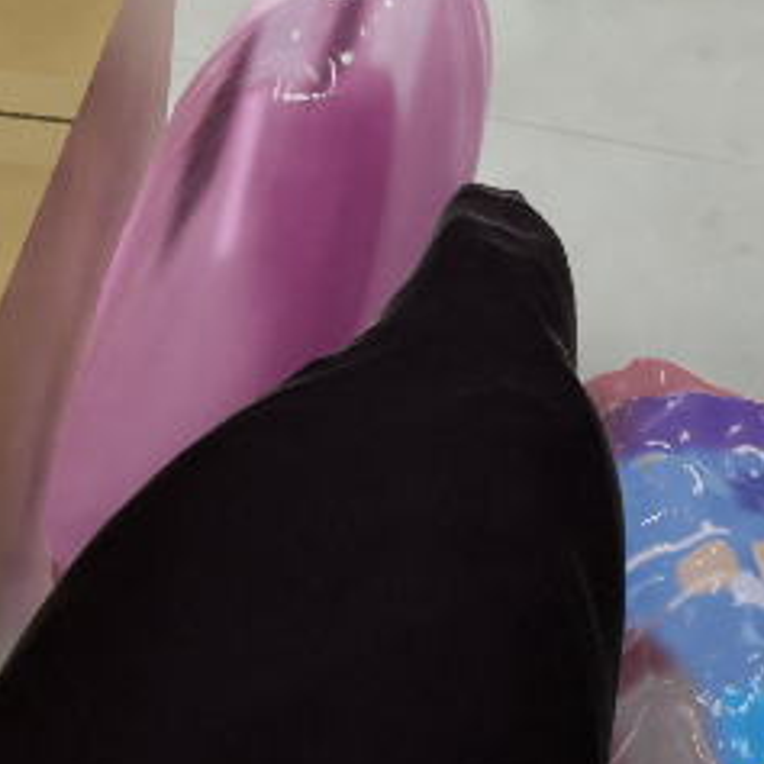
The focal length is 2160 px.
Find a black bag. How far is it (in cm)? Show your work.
Position in the image: (369, 575)
Endpoints: (45, 597), (624, 597)
Apparent span = 624 - 45 = 579 px
Physical span ≈ 22.2 cm
Distance = focal length · physical span / apparent span = 2160 · 22.2 / 579 = 82.8 cm
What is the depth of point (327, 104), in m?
0.902
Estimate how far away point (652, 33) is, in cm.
128.1
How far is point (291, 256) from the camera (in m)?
0.880
